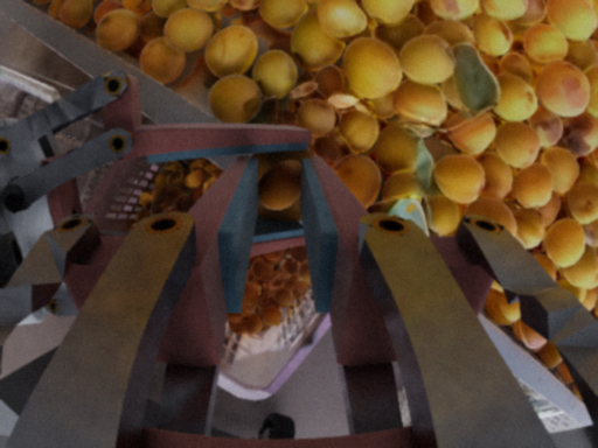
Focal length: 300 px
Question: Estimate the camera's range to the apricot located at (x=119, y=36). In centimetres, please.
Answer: 16.3 centimetres

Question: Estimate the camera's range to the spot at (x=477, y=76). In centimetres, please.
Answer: 14.1 centimetres

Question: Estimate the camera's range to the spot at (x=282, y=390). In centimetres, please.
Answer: 61.4 centimetres

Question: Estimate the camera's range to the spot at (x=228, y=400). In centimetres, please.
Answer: 60.6 centimetres

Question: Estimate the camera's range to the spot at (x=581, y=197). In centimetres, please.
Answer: 14.5 centimetres

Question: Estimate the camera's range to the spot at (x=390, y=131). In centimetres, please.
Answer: 18.5 centimetres

